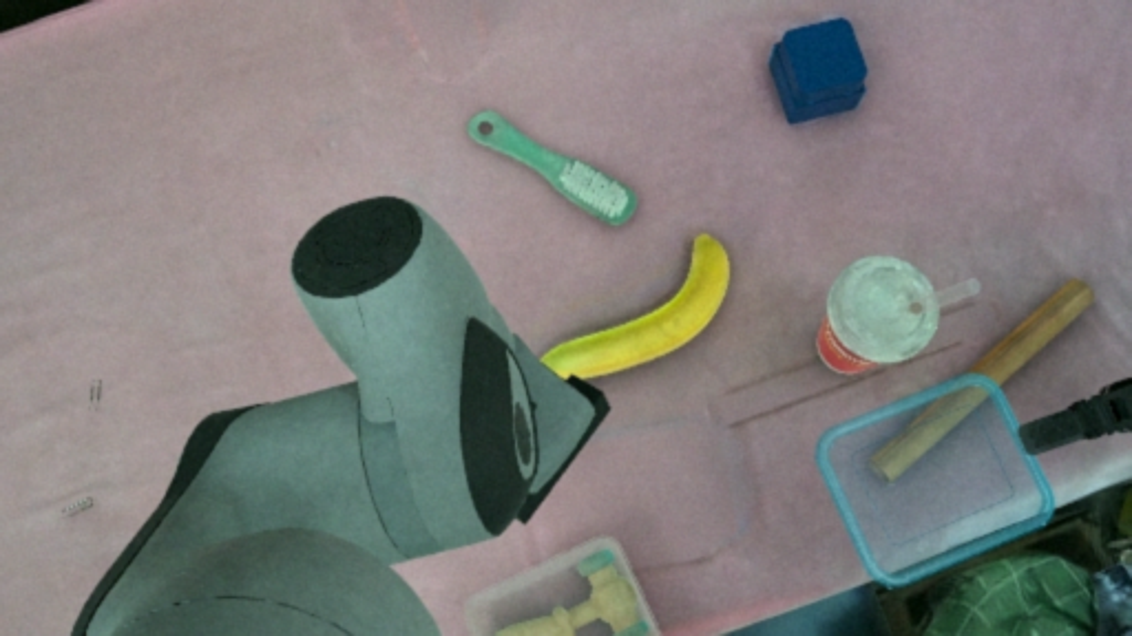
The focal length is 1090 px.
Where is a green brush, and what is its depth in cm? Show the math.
Position in the image: (598, 202)
Opposite edges: (468, 122), (632, 212)
Span in the image = sqrt((632 - 468)^2 + (212 - 122)^2) = 187 px
Real span: about 17.2 cm
Distance = focal length * real span / span in the image = 1090 * 17.2 / 187 = 100.3 cm
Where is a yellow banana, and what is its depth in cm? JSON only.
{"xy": [598, 358], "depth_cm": 90.8}
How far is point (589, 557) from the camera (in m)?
0.86
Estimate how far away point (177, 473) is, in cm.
52.5
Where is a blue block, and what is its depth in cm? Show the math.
Position in the image: (799, 65)
Opposite edges: (773, 81), (864, 59)
Span in the image = sqrt((864 - 773)^2 + (81 - 59)^2) = 94 px
Real span: about 8.5 cm
Distance = focal length * real span / span in the image = 1090 * 8.5 / 94 = 98.6 cm
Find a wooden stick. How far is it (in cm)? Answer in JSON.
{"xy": [1002, 367], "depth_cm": 91.0}
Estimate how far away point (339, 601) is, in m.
0.30
